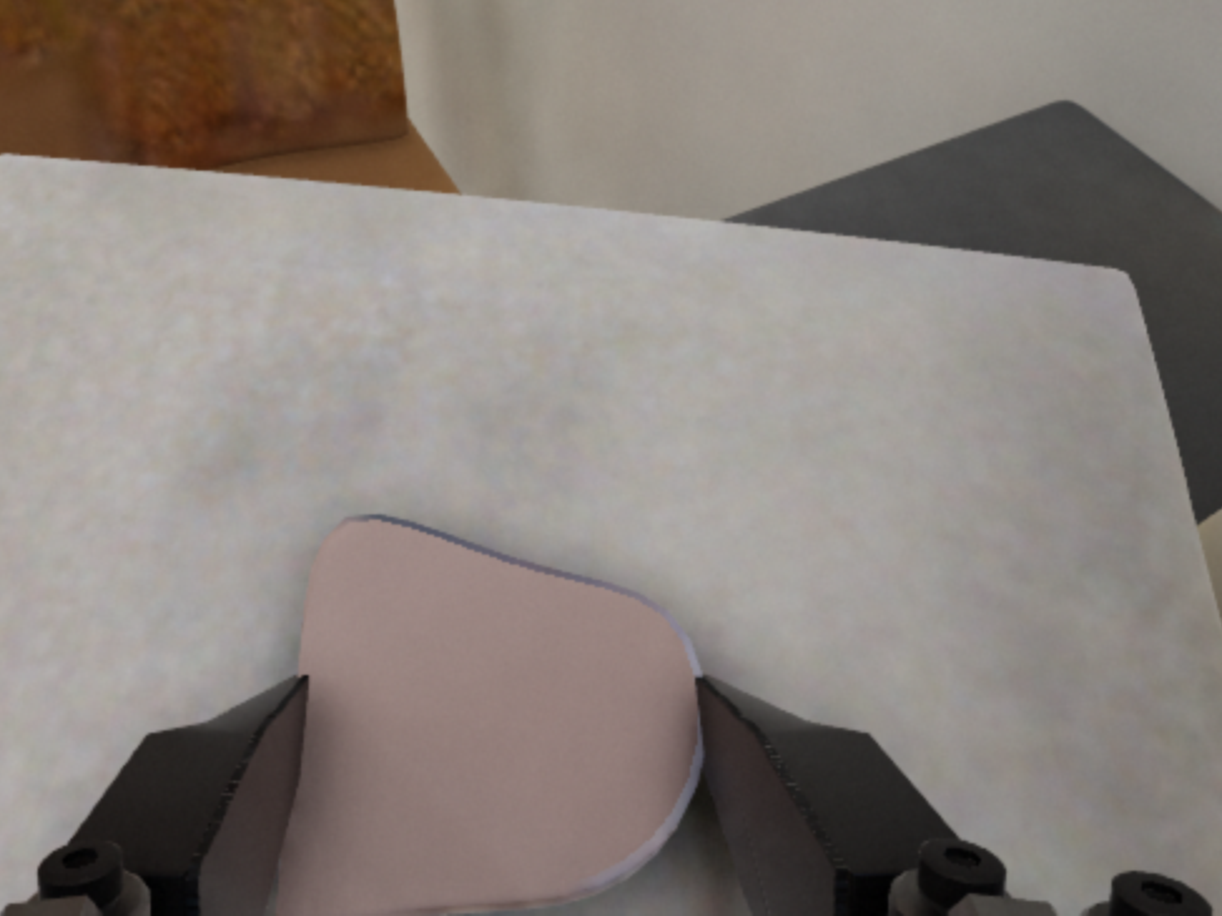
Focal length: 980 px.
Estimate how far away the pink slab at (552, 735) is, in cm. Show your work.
Actual span ≈ 5.4 cm
Edge pixels: (306, 712), (702, 749)
Span in the image = √((702 − 306)² + (749 − 712)²) = 398 px
Depth = focal length × actual span / span in the image = 980 × 5.4 / 398 = 13.3 cm
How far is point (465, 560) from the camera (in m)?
0.148
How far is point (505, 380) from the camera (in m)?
0.177
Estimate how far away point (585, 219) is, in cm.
19.9
